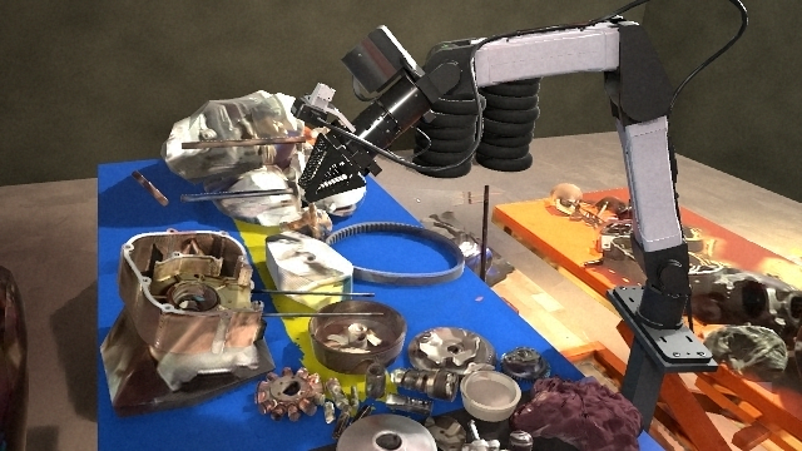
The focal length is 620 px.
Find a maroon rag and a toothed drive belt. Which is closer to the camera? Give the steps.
Maroon rag: pixel (585, 409), depth ≈ 72.9 cm
Toothed drive belt: pixel (435, 276), depth ≈ 105.5 cm
Comparison: 72.9 < 105.5
Answer: maroon rag
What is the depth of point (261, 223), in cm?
124.0
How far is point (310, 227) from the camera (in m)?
1.16
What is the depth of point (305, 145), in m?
1.51
